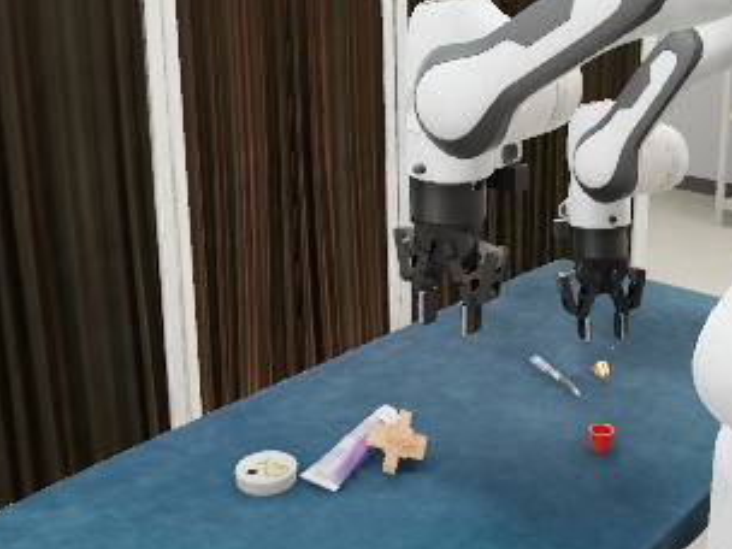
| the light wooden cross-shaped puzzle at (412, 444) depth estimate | 4.1 feet. |
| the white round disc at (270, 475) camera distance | 4.1 feet. |
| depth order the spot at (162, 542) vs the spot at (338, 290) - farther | The spot at (338, 290). |
